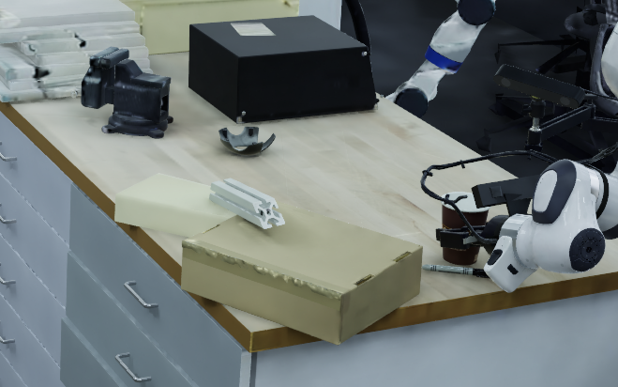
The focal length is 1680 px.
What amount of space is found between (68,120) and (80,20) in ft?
1.034

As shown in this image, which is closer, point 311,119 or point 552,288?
point 552,288

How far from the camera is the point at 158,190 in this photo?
9.821 feet

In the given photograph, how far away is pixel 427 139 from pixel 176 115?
1.738 feet

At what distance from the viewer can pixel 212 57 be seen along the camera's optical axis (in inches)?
140.64

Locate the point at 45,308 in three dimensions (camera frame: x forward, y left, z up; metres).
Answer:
(3.502, 0.549, -0.239)

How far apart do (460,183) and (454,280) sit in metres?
0.473

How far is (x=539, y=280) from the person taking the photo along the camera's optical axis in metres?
2.871

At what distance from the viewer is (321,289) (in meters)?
2.566

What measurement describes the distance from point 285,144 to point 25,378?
80.2cm

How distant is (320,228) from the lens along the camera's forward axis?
2.784 metres

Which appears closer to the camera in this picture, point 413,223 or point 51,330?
point 413,223

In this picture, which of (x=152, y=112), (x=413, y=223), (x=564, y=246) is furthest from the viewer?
(x=152, y=112)

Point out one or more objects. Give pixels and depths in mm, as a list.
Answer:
- grey marker (443, 270): 2865 mm
- brown cardboard box (330, 270): 2632 mm
- silver metal bar (253, 204): 2719 mm
- small dark grey bracket (239, 140): 3397 mm
- black equipment case (309, 49): 3545 mm
- dark grey vise (142, 94): 3403 mm

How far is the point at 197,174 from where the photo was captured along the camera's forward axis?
10.589 ft

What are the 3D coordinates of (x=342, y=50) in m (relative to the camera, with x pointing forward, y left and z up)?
(3.570, -0.072, 0.304)

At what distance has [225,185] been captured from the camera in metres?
2.888

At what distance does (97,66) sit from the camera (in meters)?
3.391
